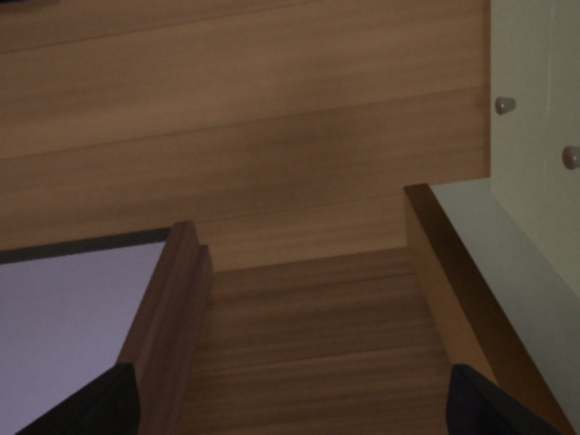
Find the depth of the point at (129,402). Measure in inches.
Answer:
4.3 in.
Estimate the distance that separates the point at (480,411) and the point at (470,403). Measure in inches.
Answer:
0.2 in.
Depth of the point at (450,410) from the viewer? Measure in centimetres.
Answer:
11.1 cm.
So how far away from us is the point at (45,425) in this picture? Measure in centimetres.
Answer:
8.2 cm.
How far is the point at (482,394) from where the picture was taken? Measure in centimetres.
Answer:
9.3 cm.
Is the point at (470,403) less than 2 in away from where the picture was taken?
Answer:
No.
